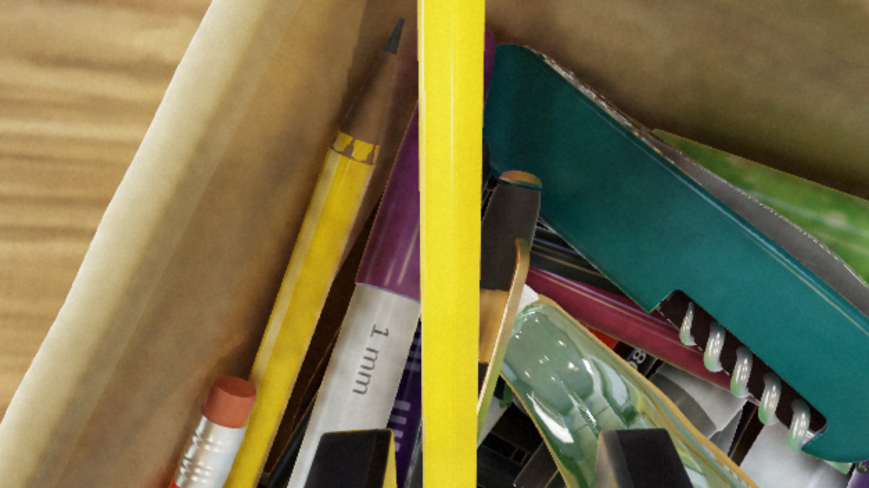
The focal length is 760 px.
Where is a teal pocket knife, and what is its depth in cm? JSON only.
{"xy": [738, 294], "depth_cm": 11.3}
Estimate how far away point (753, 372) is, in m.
0.115
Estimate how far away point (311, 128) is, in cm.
10.1
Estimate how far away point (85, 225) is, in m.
0.177
